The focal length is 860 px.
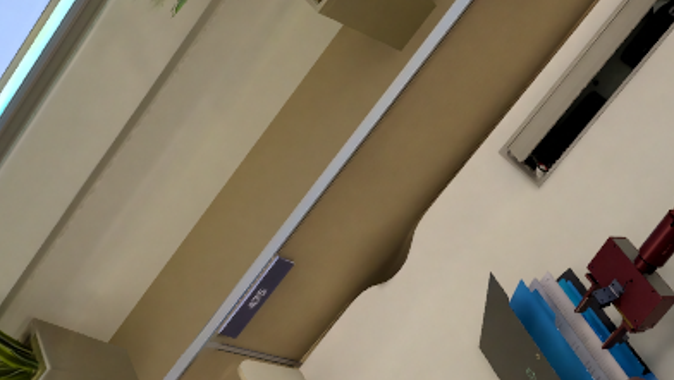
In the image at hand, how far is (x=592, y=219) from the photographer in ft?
5.36

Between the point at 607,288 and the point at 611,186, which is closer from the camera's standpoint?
the point at 607,288

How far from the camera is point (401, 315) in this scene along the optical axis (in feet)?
6.13

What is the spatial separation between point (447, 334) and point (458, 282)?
0.11 metres

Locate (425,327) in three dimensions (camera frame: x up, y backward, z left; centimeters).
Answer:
(-29.0, -181.7, -18.7)

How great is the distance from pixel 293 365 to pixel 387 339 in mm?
295

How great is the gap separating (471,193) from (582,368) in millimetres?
522

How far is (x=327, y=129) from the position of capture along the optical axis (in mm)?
3329

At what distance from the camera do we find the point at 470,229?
5.957ft

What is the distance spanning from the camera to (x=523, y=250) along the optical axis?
1714 mm

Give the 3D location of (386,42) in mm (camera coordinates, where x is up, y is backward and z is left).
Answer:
(532, -3117, -177)

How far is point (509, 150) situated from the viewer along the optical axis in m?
1.81

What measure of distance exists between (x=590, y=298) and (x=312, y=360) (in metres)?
0.75

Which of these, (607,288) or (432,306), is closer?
(607,288)

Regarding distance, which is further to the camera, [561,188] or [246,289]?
[246,289]

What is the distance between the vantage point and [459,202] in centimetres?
185.6

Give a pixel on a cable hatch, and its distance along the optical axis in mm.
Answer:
(654, 38), 1759 mm

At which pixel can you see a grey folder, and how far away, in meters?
[525,370], 1.516 meters

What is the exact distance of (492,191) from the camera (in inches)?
71.13
